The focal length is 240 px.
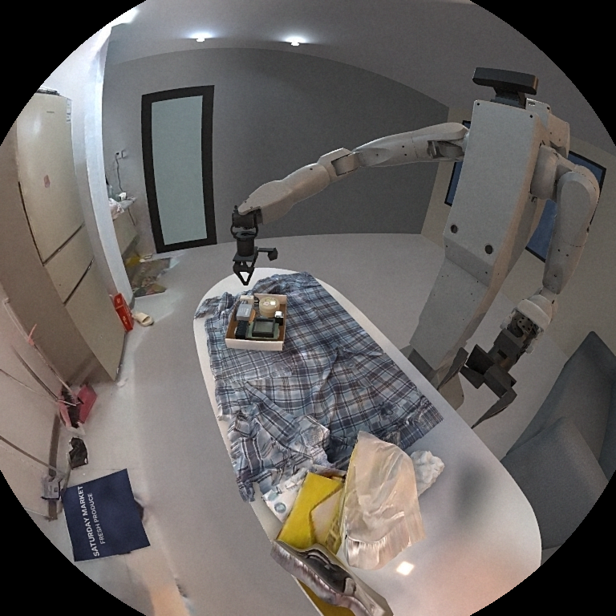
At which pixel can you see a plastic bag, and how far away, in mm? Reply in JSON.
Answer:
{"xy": [370, 514], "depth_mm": 316}

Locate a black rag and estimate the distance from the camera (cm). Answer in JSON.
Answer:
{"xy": [79, 454], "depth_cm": 76.5}

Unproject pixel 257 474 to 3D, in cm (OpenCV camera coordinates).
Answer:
(-11.1, 36.4, 42.8)

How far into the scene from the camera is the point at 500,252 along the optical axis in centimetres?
45.0

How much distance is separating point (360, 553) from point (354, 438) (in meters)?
0.300

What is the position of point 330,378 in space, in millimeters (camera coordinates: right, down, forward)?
(64, 204, 676)

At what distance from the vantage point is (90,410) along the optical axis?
1.029m

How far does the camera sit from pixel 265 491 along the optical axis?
16.02 inches

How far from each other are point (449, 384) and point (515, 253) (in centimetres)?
76.2

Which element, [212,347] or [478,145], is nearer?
[478,145]

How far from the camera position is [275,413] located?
0.554 metres

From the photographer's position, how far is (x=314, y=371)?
692mm

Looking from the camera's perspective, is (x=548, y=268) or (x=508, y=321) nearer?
(x=508, y=321)

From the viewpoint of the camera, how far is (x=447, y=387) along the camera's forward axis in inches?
40.32

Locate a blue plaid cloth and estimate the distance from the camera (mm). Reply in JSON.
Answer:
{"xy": [318, 394], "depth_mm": 614}

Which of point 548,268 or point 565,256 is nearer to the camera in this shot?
point 565,256

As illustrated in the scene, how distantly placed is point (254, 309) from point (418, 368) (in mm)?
699

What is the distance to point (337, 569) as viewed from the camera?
0.758 feet

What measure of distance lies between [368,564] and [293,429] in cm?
34.9

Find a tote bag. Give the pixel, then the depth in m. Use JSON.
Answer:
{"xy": [112, 486], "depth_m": 0.720}

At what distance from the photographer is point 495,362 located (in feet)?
1.010
